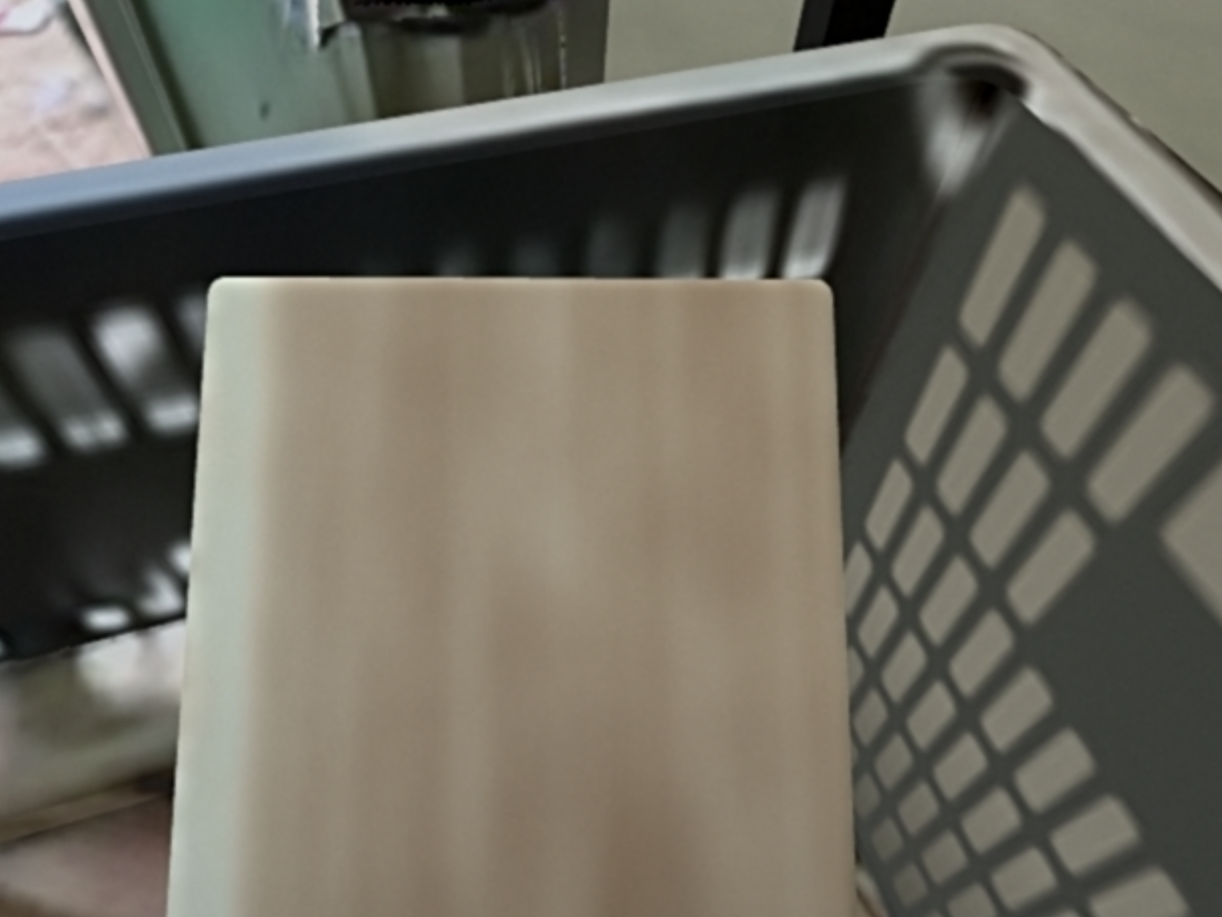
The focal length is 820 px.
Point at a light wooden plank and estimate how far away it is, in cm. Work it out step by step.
Pixel: (420, 908)
Edge pixels: (168, 895), (856, 895)
Apparent size = 856 - 168 = 688 px
Real size ≈ 4.7 cm
Distance = focal length * real size / apparent size = 820 * 4.7 / 688 = 5.6 cm
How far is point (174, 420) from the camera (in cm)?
20.6
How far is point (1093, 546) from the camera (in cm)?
20.0
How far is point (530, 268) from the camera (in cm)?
20.1
